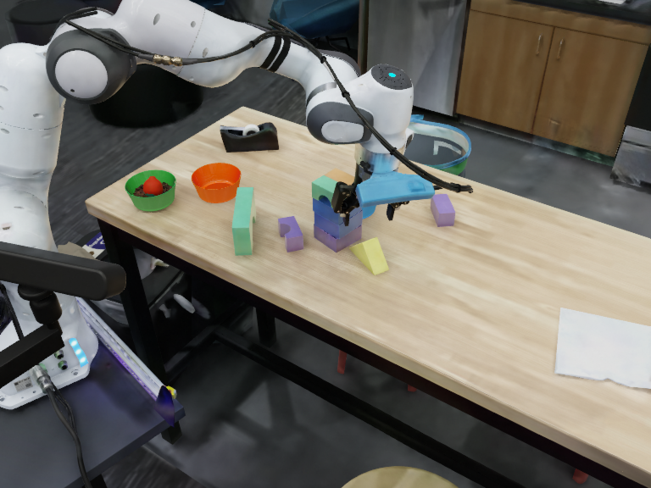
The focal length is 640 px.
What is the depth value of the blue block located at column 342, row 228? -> 1.3 m
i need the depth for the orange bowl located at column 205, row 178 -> 1.6 m
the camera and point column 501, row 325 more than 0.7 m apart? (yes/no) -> Yes
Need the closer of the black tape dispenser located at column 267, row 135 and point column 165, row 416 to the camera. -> Point column 165, row 416
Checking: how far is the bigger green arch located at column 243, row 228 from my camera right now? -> 1.3 m
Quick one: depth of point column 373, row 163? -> 1.1 m
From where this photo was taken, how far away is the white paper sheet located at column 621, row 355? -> 1.1 m
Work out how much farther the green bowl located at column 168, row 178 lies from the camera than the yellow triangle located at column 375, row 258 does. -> 0.2 m
